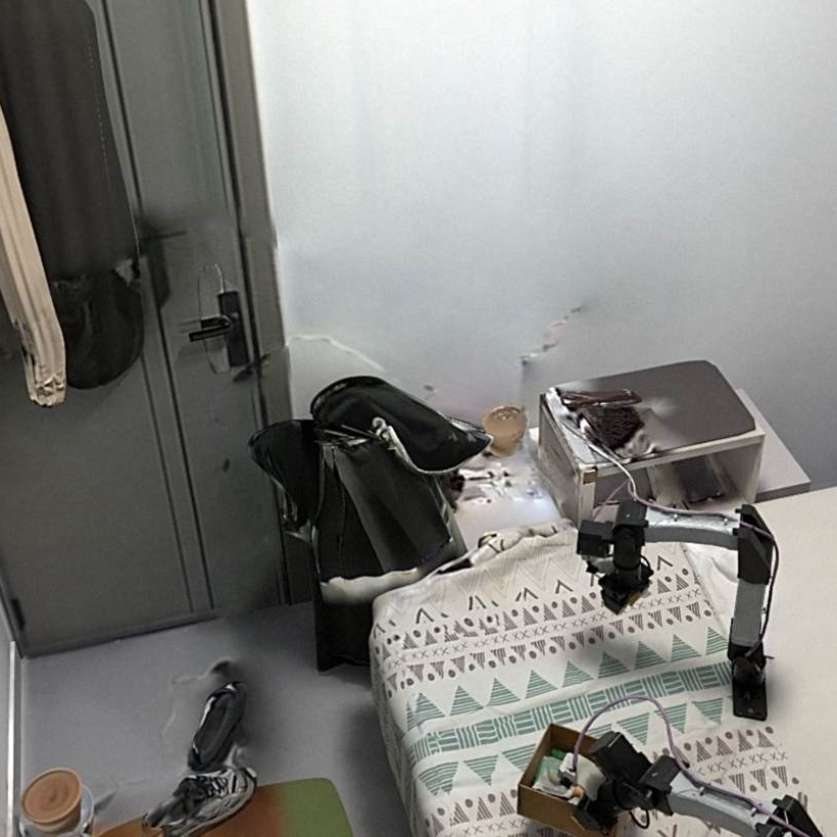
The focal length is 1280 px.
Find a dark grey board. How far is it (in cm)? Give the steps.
Pixel: (707, 413)
Opposite edges: (559, 428), (735, 394)
Span in the image = √((735 − 559)² + (428 − 394)²) = 179 px
Actual span ≈ 45.3 cm
Depth = focal length × actual span ÷ span in the image = 1280 × 45.3 ÷ 179 = 323.9 cm
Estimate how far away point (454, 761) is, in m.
2.53
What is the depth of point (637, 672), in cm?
270.0
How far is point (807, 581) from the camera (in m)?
2.91
